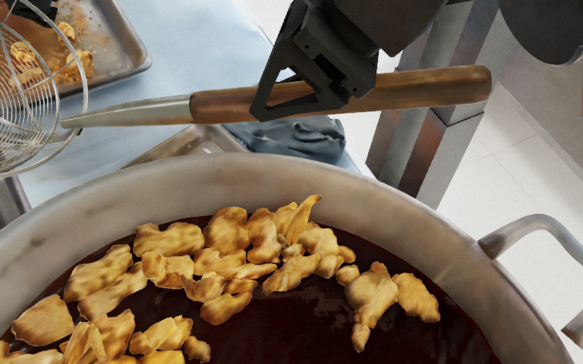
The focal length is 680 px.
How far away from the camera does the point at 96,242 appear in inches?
24.98

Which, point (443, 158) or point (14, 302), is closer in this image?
point (14, 302)

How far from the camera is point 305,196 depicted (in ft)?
2.19

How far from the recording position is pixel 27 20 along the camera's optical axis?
1170 mm

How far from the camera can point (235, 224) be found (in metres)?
0.66

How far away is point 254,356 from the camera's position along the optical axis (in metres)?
0.59

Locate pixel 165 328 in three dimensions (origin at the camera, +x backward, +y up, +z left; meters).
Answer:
(-0.582, -0.126, 0.108)

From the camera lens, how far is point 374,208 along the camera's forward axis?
2.158ft

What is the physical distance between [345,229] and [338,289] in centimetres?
6.7

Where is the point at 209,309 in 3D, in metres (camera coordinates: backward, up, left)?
(-0.603, -0.113, 0.073)

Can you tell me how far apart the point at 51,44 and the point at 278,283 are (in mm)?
726

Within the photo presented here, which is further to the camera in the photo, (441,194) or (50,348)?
(441,194)

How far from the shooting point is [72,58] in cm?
110.5

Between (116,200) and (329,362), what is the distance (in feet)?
0.80

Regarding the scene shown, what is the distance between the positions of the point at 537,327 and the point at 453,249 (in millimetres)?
99

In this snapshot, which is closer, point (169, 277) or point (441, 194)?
point (169, 277)

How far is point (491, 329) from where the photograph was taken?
24.19 inches
